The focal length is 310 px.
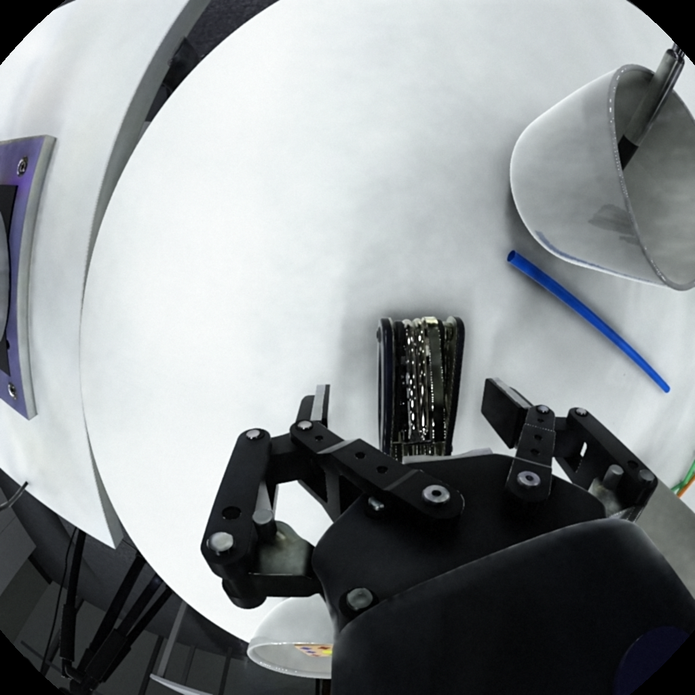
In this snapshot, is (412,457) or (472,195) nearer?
(412,457)

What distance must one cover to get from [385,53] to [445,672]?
231mm

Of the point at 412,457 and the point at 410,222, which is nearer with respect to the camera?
the point at 412,457

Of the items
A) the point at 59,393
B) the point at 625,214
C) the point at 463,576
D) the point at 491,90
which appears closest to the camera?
the point at 463,576

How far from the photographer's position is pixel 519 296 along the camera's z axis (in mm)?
164

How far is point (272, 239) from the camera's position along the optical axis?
0.503 feet

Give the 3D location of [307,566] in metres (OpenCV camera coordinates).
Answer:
(-0.010, 0.052, 0.061)

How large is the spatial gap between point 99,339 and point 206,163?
13.9 centimetres

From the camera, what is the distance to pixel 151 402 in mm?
181

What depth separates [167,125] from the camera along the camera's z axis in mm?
129

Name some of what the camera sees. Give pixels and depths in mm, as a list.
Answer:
- pen (625, 142): 72 mm
- blue stick (533, 273): 152 mm

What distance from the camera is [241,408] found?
0.18 meters

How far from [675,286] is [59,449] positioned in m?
0.45

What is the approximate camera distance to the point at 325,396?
0.14m

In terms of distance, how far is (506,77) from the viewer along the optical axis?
121 mm

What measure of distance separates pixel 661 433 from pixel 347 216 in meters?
0.39

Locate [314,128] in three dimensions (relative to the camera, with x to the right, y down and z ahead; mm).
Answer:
(-18, -117, 135)

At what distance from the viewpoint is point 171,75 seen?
14.6 cm
